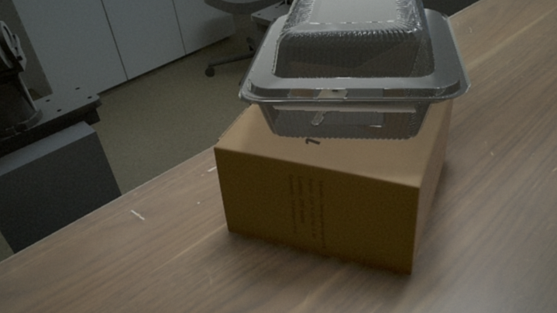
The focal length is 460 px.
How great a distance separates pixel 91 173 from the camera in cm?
57.9

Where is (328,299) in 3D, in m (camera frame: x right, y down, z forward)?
(0.035, 0.101, 0.330)

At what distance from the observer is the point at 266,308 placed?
330mm

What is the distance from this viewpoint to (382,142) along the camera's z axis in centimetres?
32.7

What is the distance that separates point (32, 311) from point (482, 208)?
1.190 ft

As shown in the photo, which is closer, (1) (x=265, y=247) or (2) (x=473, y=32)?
(1) (x=265, y=247)

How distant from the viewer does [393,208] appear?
0.306 meters

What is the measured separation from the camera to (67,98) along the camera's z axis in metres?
0.598

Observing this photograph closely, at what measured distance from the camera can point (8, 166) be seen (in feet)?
1.705

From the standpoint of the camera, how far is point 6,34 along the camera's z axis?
0.496 metres

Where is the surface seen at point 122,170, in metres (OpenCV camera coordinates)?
(-0.672, 0.062, 1.996)

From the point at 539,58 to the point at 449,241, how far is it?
1.153 ft

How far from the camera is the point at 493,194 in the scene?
398 mm

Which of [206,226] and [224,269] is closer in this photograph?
[224,269]

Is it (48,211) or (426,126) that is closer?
(426,126)

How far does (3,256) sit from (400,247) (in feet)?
5.663

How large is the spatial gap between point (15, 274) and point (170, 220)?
13.0cm
